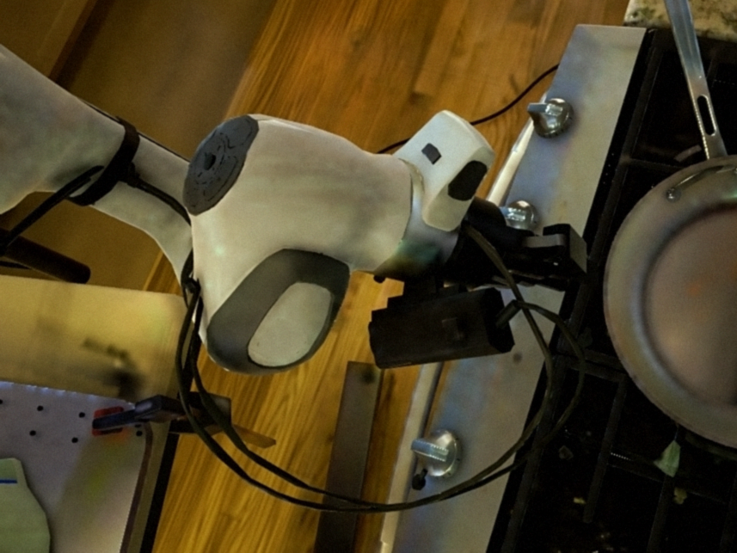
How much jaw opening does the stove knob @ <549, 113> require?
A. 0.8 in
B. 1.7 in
B.
